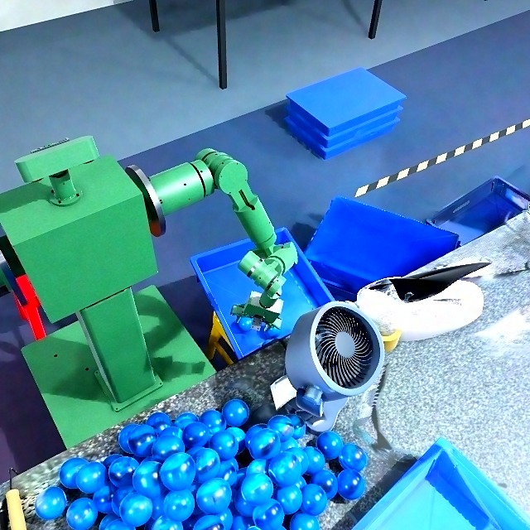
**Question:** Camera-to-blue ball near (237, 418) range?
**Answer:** Approx. 1.2 m.

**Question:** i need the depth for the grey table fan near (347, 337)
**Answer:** Approx. 1.2 m.

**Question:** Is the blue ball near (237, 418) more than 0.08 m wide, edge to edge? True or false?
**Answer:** False.

